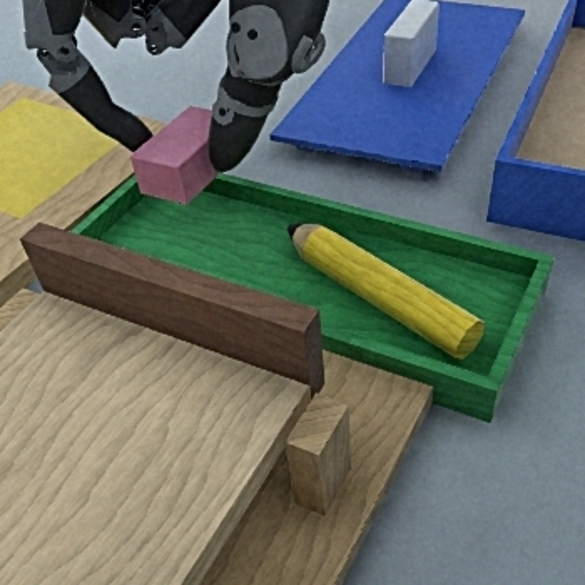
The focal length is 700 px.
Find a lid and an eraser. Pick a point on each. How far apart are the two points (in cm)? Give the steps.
Lid: at (425, 69), depth ≈ 33.1 cm
Eraser: at (176, 166), depth ≈ 22.4 cm
Gap in the image plane ≈ 12.2 cm
Depth gap = 33.1 − 22.4 = 10.7 cm
Distance = √(gap in the image plane² + depth gap²) = √(12.2² + 10.7²) = 16.2 cm
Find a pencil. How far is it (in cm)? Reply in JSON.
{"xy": [388, 289], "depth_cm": 21.8}
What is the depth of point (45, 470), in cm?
15.7
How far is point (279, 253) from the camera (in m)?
0.25
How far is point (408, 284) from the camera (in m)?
0.22
